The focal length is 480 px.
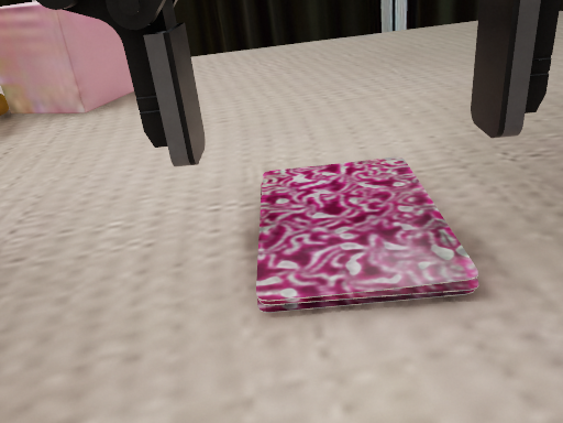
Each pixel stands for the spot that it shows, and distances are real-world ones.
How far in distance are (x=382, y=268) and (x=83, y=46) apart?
0.292 metres

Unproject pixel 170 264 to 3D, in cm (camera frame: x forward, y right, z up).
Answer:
(15.3, -3.6, -1.7)

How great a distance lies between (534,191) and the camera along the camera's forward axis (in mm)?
174

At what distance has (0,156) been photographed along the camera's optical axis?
10.65 inches

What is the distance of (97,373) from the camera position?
114 millimetres

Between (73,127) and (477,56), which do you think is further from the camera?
(73,127)

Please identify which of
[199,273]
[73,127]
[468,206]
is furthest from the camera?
[73,127]

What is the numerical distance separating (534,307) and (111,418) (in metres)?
0.103

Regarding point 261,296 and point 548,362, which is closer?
point 548,362

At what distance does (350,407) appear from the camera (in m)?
0.099

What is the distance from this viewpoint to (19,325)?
0.133m

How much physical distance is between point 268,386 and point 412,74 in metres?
0.301

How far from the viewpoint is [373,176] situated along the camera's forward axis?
0.184 metres

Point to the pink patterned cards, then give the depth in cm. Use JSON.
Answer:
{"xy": [361, 243], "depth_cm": 14.2}

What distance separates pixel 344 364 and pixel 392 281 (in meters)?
0.027

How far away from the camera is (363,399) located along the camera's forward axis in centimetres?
10.0

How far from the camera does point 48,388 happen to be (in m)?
0.111

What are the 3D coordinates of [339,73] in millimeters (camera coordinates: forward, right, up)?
(380, 46, 110)
